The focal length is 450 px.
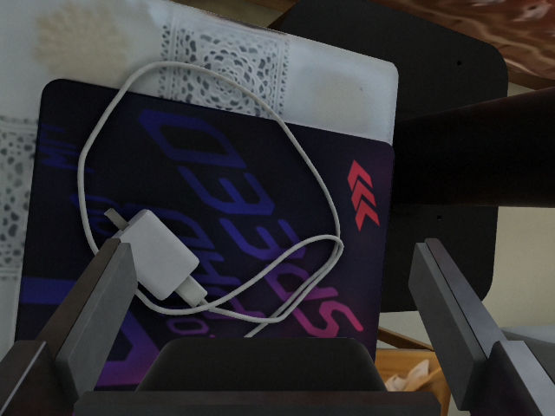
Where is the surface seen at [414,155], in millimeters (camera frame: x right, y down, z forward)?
(220, -84, 716)

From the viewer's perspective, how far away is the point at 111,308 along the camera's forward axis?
125 mm

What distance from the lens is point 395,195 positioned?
80.4cm

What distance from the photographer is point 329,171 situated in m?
0.397

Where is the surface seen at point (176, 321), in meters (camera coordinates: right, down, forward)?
(-0.077, 0.087, 0.342)

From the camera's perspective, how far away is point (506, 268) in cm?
159.7

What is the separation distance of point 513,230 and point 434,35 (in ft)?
3.250

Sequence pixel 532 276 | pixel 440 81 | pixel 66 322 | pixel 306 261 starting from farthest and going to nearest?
1. pixel 532 276
2. pixel 440 81
3. pixel 306 261
4. pixel 66 322

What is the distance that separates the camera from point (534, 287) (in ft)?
5.469

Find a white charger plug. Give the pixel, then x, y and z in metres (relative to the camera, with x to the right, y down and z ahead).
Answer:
(161, 272), at (-0.080, 0.045, 0.309)

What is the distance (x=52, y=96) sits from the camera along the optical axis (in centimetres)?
30.2

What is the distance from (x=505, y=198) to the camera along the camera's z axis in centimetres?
61.0

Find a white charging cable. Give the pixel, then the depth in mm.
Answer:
(327,268), 390 mm

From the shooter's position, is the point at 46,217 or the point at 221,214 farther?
the point at 221,214

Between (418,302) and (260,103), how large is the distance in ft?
0.793

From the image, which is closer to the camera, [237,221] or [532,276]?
[237,221]

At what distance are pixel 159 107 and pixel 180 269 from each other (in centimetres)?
12.1

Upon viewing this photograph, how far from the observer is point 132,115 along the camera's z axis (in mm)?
324

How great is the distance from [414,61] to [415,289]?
32.58 inches
